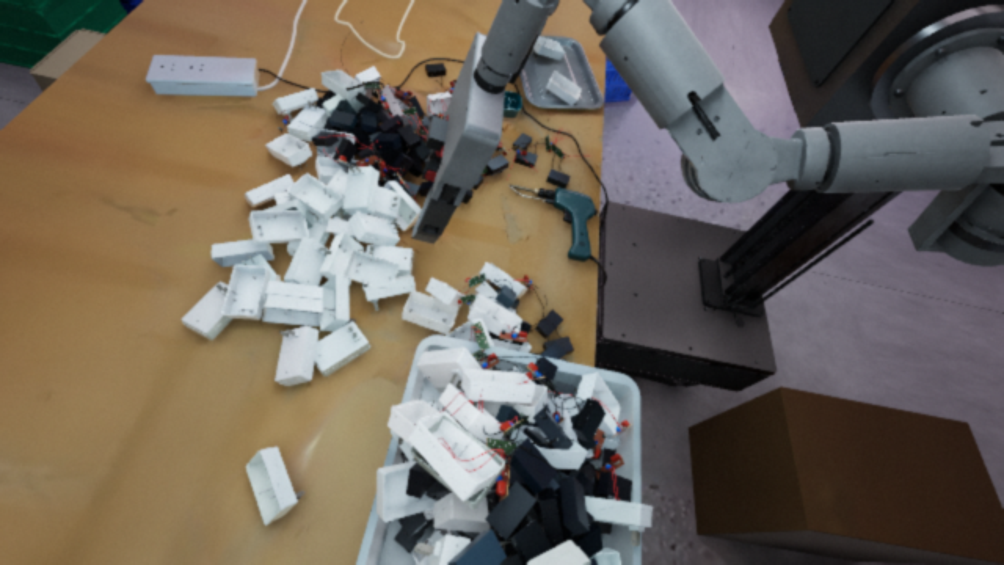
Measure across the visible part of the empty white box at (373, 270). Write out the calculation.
Actual size ≈ 8.9 cm
Edges: (346, 262), (395, 278)
Size in pixels = √((395 - 346)² + (278 - 262)²) = 52 px
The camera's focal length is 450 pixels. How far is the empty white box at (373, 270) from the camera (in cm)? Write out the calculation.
Distance = focal length × actual size / size in pixels = 450 × 8.9 / 52 = 77.0 cm
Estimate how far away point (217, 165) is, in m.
0.897
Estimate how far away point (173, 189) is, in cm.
85.3
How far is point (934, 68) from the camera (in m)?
0.564
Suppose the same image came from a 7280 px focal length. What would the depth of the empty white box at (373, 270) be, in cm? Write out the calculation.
Distance = focal length × actual size / size in pixels = 7280 × 8.9 / 52 = 1246.0 cm
